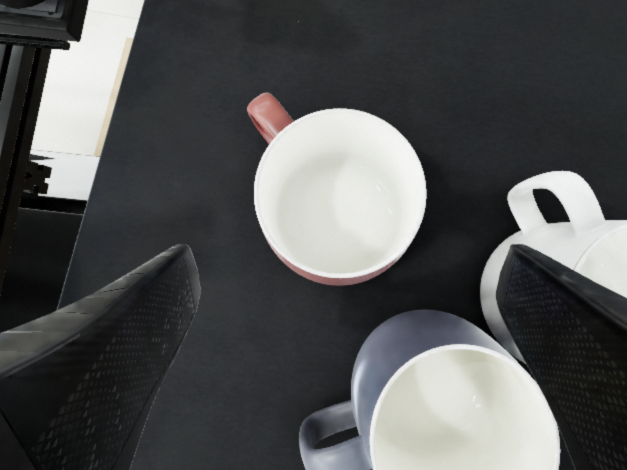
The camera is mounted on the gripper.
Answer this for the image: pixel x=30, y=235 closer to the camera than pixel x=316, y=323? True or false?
False.
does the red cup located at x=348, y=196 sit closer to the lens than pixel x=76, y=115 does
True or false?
True.
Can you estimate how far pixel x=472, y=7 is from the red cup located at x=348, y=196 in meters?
Around 0.170 meters.
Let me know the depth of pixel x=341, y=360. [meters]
It's about 0.248 meters away.
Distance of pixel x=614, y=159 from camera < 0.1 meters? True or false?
False.
